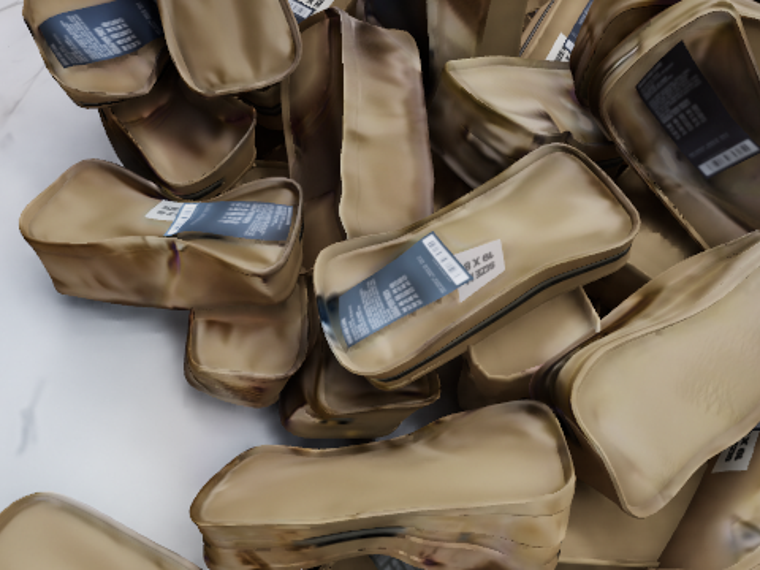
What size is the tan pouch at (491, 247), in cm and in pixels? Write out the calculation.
Real size ~ 19.0 cm
Edges: (326, 338), (612, 182)
Size in the image = sqrt((612 - 326)**2 + (338 - 182)**2) = 326 px
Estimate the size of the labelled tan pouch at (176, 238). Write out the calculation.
Real size ~ 19.2 cm
Edges: (19, 222), (302, 251)
Size in the image = sqrt((302 - 19)**2 + (251 - 222)**2) = 284 px
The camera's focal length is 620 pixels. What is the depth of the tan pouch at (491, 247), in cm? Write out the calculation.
Distance from the camera = focal length * real size / size in the image = 620 * 19.0 / 326 = 36.1 cm
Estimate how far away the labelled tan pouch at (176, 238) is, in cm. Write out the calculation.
Distance from the camera = focal length * real size / size in the image = 620 * 19.2 / 284 = 41.9 cm
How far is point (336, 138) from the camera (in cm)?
41.6
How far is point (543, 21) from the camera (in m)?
0.509
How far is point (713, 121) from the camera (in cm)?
35.9
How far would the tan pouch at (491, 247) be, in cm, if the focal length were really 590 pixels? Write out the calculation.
Distance from the camera = focal length * real size / size in the image = 590 * 19.0 / 326 = 34.4 cm
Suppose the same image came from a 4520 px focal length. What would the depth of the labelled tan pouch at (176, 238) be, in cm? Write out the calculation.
Distance from the camera = focal length * real size / size in the image = 4520 * 19.2 / 284 = 305.6 cm
